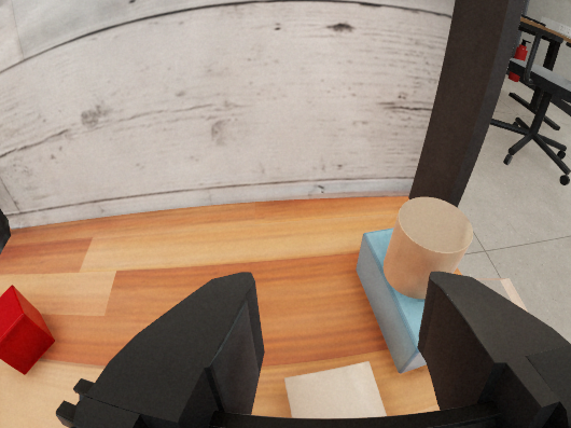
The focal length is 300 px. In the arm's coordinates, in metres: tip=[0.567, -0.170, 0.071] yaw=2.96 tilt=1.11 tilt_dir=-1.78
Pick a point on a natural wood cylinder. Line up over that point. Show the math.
Natural wood cylinder: at (430, 238)
Spot straight below the gripper: (329, 376)
Offset right in the picture ≈ 0.031 m
Offset up in the picture ≈ 0.028 m
Picture right, in the arm's axes = (cos(yaw), sin(yaw)) = (cos(2.96), sin(2.96)) = (-0.984, 0.181)
Picture up, in the arm's axes = (-sin(yaw), cos(yaw)) = (-0.181, -0.984)
Move = offset right · picture right + offset up · picture up = 0.031 · (-0.984, 0.181) + 0.028 · (-0.181, -0.984) = (-0.036, -0.022) m
Target = tip + move = (0.567, -0.170) + (-0.036, -0.022) = (0.531, -0.192) m
Length of the move = √((-0.036)² + (-0.022)²) = 0.042 m
Already lined up (within 0.02 m)? 0.042 ≥ 0.02, so no
